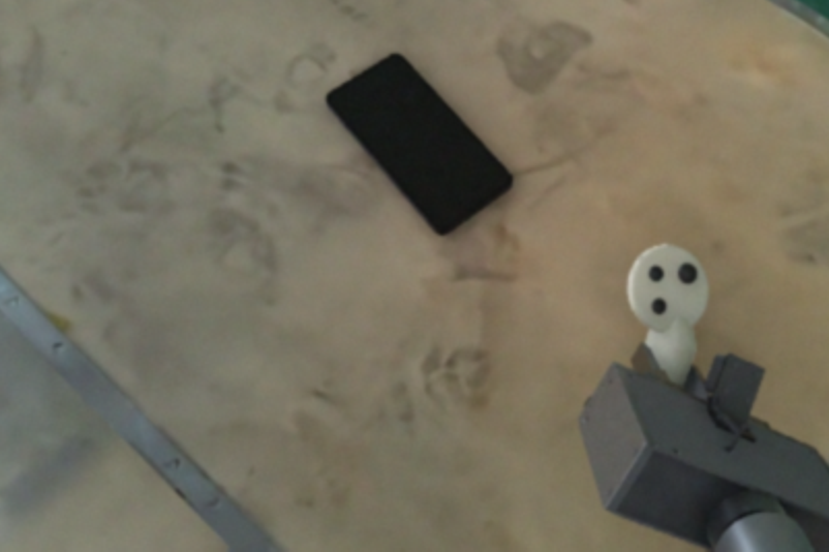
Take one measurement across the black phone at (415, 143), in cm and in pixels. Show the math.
Physical size ≈ 8.0 cm
Edge pixels: (382, 172), (453, 111)
Size in pixels = √((453 - 382)² + (172 - 111)²) = 94 px
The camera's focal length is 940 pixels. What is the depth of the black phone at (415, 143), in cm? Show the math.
Depth = focal length × physical size / size in pixels = 940 × 8.0 / 94 = 80.0 cm
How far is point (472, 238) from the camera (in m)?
0.748
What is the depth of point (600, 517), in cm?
65.6
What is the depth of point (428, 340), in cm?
70.7
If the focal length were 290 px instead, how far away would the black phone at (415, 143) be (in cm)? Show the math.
Depth = focal length × physical size / size in pixels = 290 × 8.0 / 94 = 24.7 cm
